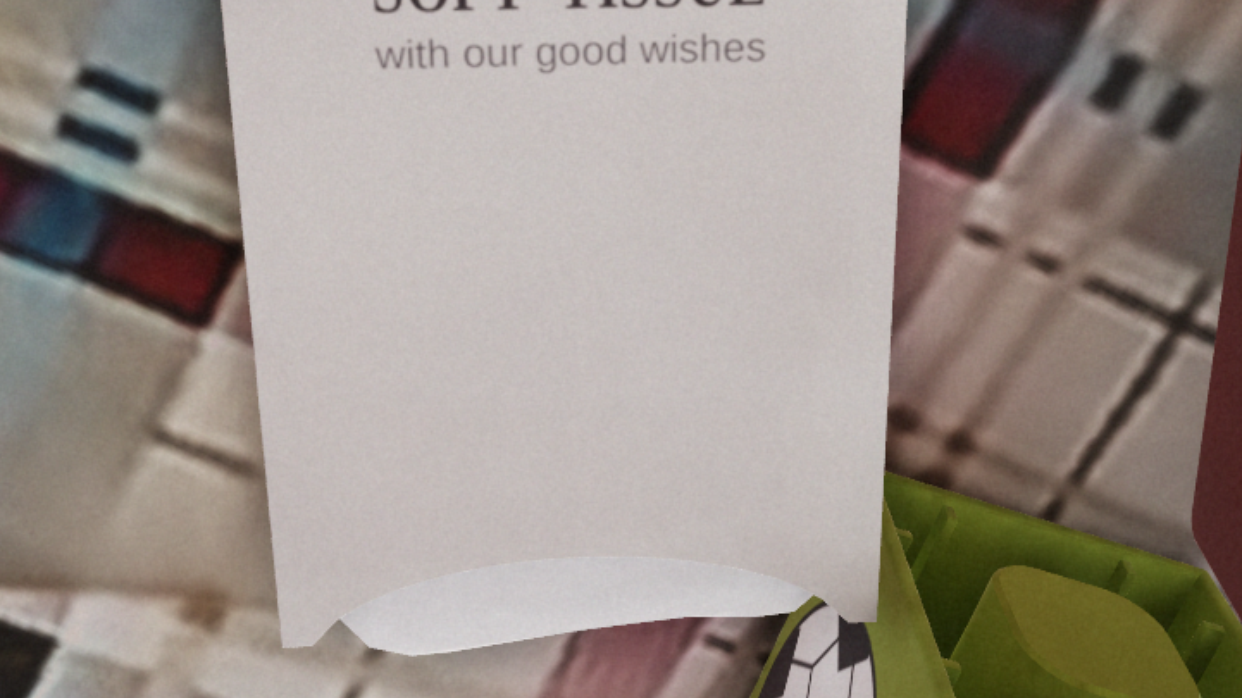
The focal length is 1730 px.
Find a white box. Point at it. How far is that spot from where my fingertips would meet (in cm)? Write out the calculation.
Where the fingertips would meet: at (567, 306), depth ≈ 7.5 cm
White box: at (670, 192), depth ≈ 10.8 cm
Ahead = object depth − fingertip depth = 10.8 − 7.5 = 3.3 cm
Right of the fingertips ≈ 0.5 cm
Down from the fingertips ≈ -0.4 cm
Straight-line distance = √(ahead² + right² + down²) = √(3.3² + 0.5² + (-0.4)²) = 3.4 cm
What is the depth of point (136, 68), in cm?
12.4
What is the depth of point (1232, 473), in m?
0.07
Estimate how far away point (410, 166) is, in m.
0.11
